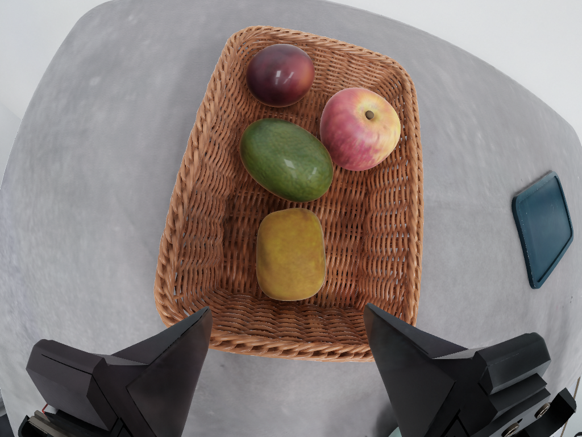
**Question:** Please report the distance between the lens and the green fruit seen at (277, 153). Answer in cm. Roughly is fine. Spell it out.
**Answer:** Nineteen centimetres.

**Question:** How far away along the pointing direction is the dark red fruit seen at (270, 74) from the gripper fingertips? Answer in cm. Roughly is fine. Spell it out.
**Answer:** Twelve centimetres.

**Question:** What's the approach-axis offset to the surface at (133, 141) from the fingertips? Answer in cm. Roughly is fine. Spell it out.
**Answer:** Fourteen centimetres.

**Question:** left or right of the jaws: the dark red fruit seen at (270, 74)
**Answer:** Left.

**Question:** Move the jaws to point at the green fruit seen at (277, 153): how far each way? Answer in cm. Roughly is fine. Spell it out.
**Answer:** Left: one centimetre; up: eight centimetres.

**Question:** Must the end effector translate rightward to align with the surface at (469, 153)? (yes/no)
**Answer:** Yes.

